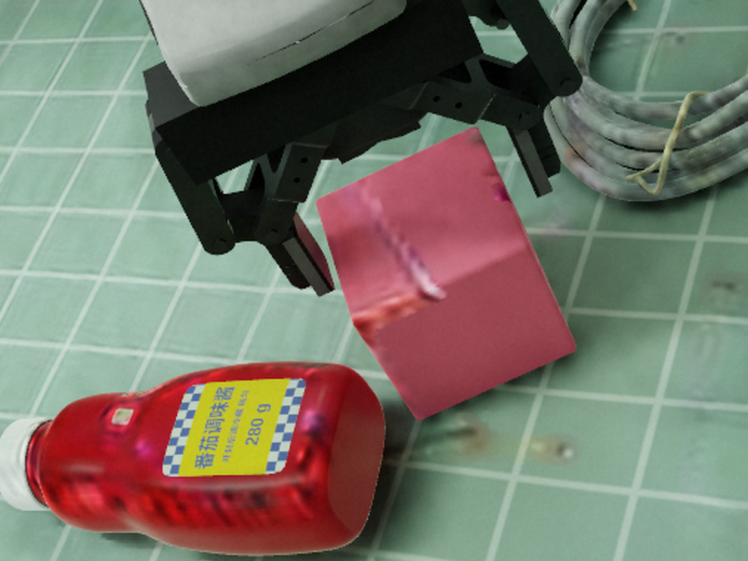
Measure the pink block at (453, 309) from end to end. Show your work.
True span ≈ 9.7 cm
Opposite edges: (389, 166), (489, 389)
Span in pixels = √((489 - 389)² + (389 - 166)²) = 244 px
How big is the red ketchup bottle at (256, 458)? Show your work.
True span ≈ 14.7 cm
Opposite edges: (26, 458), (381, 458)
Span in pixels = 381 - 26 = 355 px
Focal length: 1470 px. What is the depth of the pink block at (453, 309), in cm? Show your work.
Distance from the camera = focal length · true span / span in pixels = 1470 · 9.7 / 244 = 58.4 cm
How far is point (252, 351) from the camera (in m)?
0.65
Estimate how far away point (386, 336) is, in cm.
55.1
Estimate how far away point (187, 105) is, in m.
0.40
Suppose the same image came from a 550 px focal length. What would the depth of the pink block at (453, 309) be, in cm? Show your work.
Distance from the camera = focal length · true span / span in pixels = 550 · 9.7 / 244 = 21.9 cm
